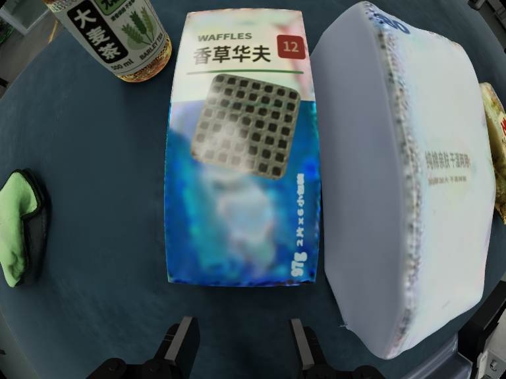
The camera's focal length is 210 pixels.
**Question:** Shift the hand to face the spot at 137,201: how much over and up or down, in centimetres? Count right and up as positive.
**Answer:** (-9.8, 6.5)

**Question:** Shift the hand to face the spot at 151,259: how much over and up or down, in centimetres? Count right and up as positive.
**Answer:** (-8.5, 1.2)

**Question:** Shift the hand to face the spot at 119,226: how much over and up or down, in centimetres? Count right and up as positive.
**Answer:** (-12.0, 4.0)

**Question:** By how much should the gripper move forward to bring its tips level with the spot at 151,259, in centimetres?
**Answer:** 7.2

**Question:** If we only count the gripper's forward direction, how far is the spot at 137,201 from the fingertips, in centimetres?
**Answer:** 7.9

